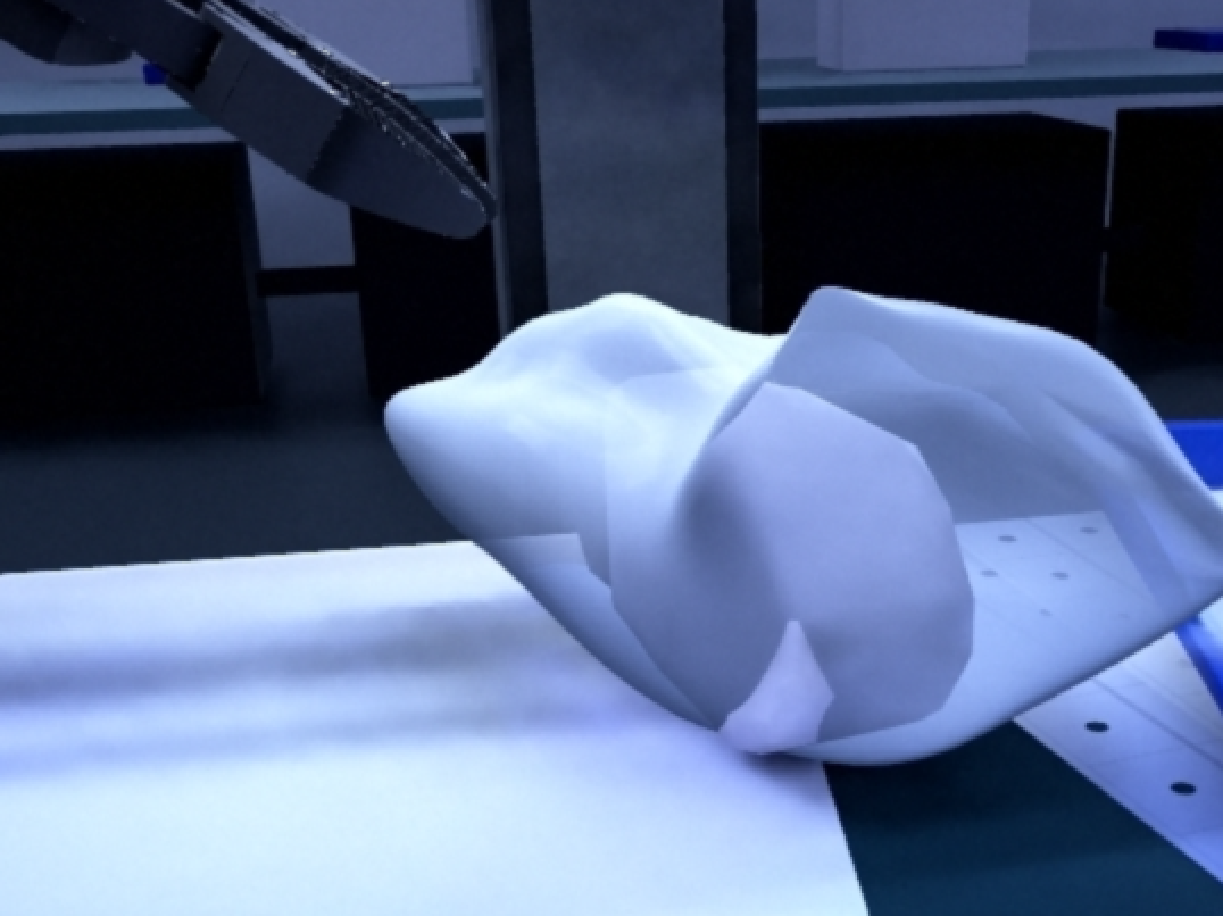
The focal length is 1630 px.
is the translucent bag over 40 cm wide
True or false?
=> False
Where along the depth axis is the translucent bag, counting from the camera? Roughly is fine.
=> Approx. 45 cm
